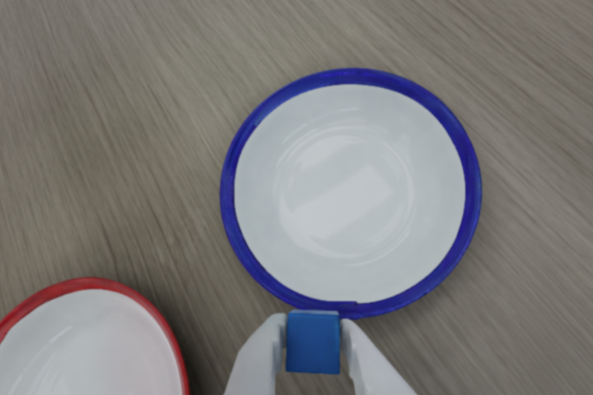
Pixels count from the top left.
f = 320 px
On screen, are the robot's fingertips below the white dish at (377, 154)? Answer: Yes.
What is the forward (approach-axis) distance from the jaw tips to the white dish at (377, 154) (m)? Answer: 0.086 m forward.
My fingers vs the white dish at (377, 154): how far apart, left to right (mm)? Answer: It's 49 mm to the right.
